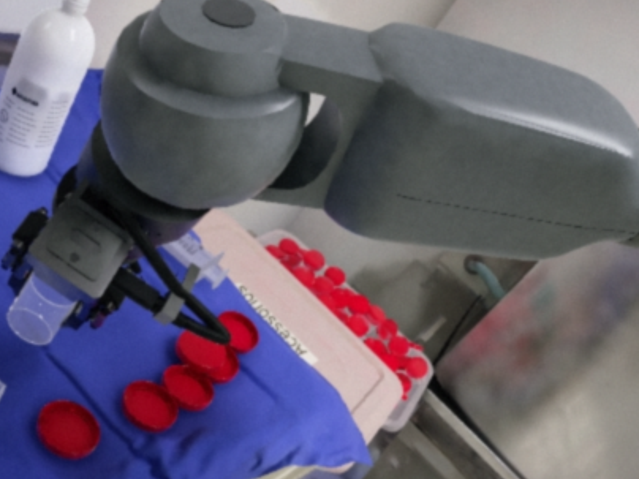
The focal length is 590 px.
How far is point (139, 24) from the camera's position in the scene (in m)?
0.235

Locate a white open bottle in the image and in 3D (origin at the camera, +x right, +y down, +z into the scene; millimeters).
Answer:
(35, 81), at (-300, -169, 565)

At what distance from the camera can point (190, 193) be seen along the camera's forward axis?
0.242 meters

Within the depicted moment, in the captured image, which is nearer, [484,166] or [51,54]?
[484,166]

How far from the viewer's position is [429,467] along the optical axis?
209.0 cm

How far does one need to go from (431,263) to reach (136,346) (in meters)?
1.630

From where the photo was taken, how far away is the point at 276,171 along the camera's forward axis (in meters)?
0.255

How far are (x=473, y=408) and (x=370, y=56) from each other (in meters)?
1.381

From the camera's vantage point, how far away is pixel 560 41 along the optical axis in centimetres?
174.4

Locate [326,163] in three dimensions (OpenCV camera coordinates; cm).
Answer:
(0.3, -3.5, 27.3)

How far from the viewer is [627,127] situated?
274mm

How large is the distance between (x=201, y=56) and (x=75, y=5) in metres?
0.441

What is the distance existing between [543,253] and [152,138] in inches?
8.53

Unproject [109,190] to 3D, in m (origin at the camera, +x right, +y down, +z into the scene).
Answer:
(-0.099, -0.023, 0.268)

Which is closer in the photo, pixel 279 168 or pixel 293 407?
pixel 279 168

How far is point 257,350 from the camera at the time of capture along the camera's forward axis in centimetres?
65.8

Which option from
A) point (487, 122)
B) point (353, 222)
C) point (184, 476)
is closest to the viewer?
point (487, 122)

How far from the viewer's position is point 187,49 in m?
0.209
